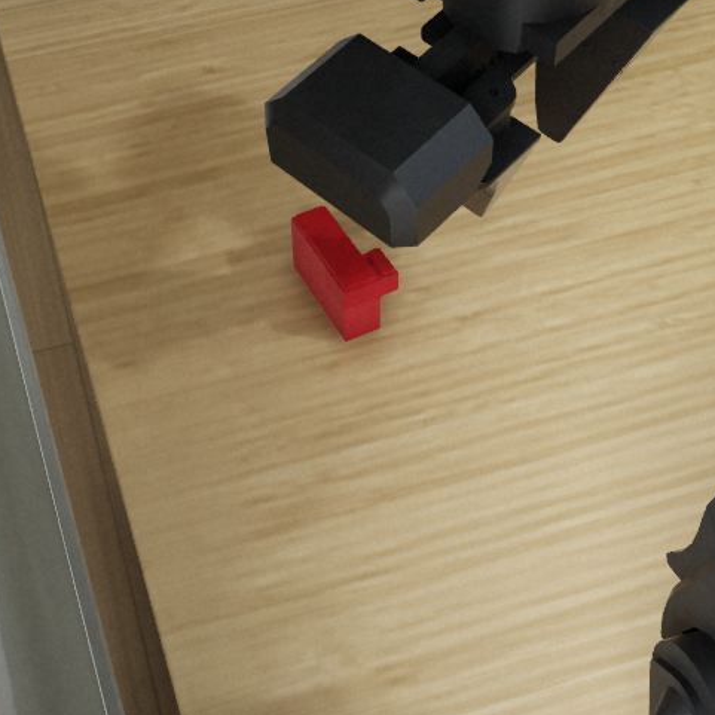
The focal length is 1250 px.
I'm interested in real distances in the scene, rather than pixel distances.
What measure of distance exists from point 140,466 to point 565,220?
0.215 m

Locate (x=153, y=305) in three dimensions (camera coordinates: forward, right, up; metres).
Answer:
(0.519, -0.085, 0.022)

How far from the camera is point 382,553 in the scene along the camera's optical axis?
1.455 ft

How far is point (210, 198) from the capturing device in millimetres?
560

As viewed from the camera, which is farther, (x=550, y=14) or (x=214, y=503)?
(x=214, y=503)

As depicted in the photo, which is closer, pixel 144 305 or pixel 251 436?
pixel 251 436

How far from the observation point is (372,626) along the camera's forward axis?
0.426m

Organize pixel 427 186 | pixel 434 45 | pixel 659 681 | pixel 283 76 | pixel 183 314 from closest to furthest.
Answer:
pixel 659 681, pixel 427 186, pixel 434 45, pixel 183 314, pixel 283 76

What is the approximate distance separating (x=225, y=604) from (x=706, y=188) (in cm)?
28.8

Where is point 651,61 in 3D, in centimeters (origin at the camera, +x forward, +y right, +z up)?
(61.9, 14.4, 14.5)

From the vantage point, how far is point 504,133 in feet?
1.292

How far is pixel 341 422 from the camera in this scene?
1.575 feet

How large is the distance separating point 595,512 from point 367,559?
0.084m

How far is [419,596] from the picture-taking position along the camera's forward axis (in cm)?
43.3

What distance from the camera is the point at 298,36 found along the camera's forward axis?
63.5 centimetres

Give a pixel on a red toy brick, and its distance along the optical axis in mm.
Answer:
[338, 281], 487 mm

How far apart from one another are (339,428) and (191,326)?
0.265ft

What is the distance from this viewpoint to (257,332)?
0.509 m
